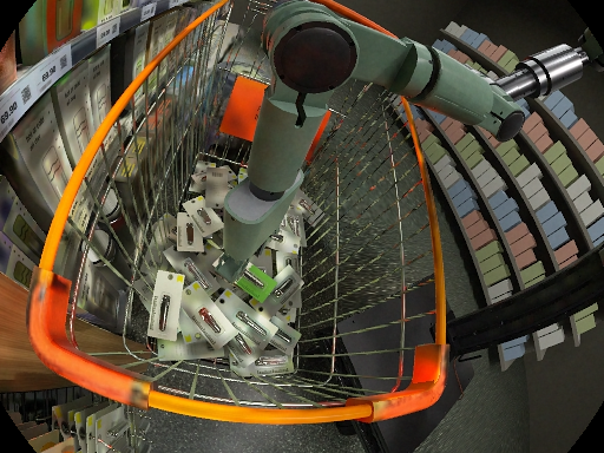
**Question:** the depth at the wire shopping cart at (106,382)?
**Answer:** I'd estimate 0.086 meters.

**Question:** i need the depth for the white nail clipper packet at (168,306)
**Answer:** Close to 0.345 meters.

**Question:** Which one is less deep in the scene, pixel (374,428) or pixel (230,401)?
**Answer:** Pretty sure it's pixel (230,401).

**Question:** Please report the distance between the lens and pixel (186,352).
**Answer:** Around 0.349 meters.

